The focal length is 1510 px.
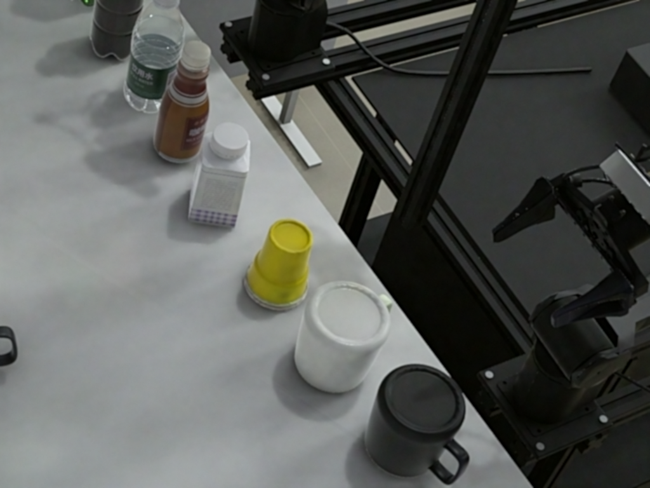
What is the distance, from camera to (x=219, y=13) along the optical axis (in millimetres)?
2553

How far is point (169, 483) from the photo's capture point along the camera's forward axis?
152.4 centimetres

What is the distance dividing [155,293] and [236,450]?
0.214 metres

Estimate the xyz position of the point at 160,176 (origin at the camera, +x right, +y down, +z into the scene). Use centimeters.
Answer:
(-19.4, -7.9, 178.3)

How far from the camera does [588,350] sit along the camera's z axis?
1.601 m

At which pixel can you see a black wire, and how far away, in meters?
(373,58), 2.060 meters

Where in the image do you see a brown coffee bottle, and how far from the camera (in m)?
[176, 112], 1.733 m

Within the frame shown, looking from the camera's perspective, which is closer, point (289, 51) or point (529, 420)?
point (529, 420)

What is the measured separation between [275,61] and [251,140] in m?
0.178

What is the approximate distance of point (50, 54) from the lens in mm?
1870

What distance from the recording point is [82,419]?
155.0cm

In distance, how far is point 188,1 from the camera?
2486mm

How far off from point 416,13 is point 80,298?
76.4 centimetres

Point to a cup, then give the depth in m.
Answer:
(411, 409), 1.537 m

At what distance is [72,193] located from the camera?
5.699 feet

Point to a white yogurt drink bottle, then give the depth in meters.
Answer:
(216, 214), 1.738 meters

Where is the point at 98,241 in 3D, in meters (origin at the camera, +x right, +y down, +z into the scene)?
(-0.256, -0.003, 1.701)

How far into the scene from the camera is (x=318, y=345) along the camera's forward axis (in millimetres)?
1579

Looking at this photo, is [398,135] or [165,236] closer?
[165,236]

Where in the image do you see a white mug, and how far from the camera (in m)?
(357, 316), 1.598 m

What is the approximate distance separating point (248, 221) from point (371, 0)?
507 millimetres

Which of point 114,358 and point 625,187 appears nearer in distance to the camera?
point 625,187
